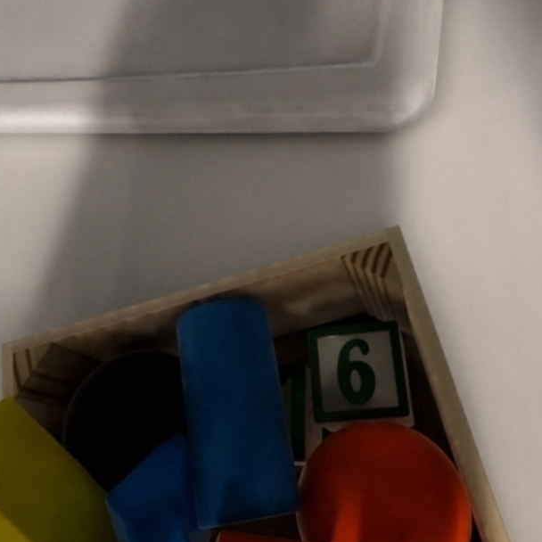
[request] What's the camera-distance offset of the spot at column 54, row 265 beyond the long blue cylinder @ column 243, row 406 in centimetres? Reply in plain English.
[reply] 11.1 cm, approximately.
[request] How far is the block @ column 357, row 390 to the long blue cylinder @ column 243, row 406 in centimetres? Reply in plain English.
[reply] Around 4.1 cm.
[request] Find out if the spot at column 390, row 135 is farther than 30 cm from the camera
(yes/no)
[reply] No
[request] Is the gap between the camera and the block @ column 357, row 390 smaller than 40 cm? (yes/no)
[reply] Yes
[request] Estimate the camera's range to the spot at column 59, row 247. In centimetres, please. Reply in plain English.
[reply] 27.3 cm from the camera.
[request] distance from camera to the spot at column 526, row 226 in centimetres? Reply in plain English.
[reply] Maybe 21.9 cm.
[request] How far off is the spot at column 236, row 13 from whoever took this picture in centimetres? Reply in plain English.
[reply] 28.1 cm from the camera.
